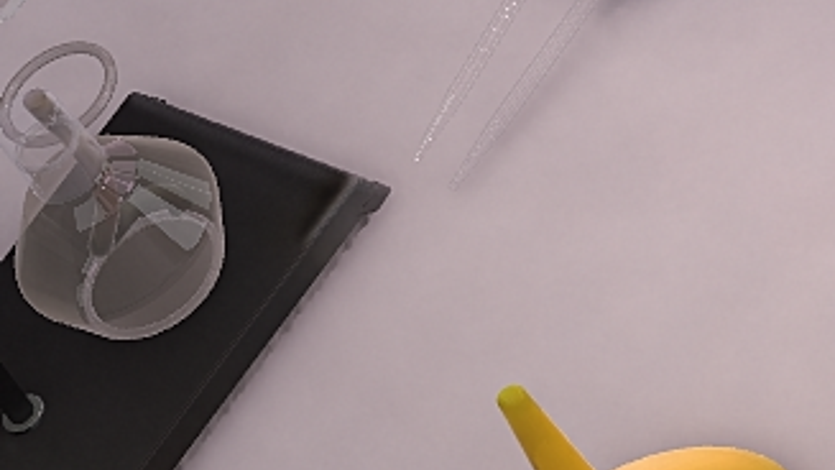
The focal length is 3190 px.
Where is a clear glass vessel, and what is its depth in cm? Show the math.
Pixel: (134, 261)
Edges: (18, 237), (224, 237)
Apparent size = 224 - 18 = 206 px
Physical size ≈ 7.1 cm
Distance = focal length * physical size / apparent size = 3190 * 7.1 / 206 = 109.9 cm
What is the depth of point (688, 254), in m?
1.096
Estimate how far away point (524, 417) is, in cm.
92.0
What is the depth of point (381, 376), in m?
1.105
